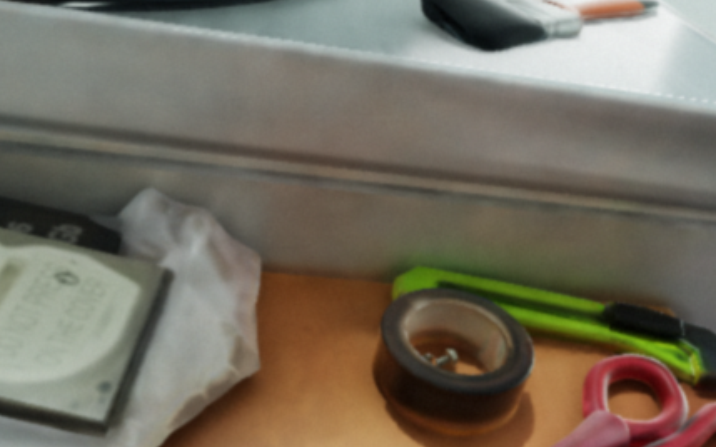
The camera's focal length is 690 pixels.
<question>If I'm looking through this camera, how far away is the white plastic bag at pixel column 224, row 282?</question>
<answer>The camera sees the white plastic bag at pixel column 224, row 282 at a depth of 273 mm.</answer>
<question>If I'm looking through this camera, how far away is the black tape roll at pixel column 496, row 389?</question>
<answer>The camera sees the black tape roll at pixel column 496, row 389 at a depth of 240 mm.</answer>
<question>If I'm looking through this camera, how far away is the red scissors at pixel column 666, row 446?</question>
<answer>The camera sees the red scissors at pixel column 666, row 446 at a depth of 245 mm.</answer>
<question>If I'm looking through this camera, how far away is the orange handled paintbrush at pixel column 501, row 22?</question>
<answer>The camera sees the orange handled paintbrush at pixel column 501, row 22 at a depth of 316 mm.</answer>
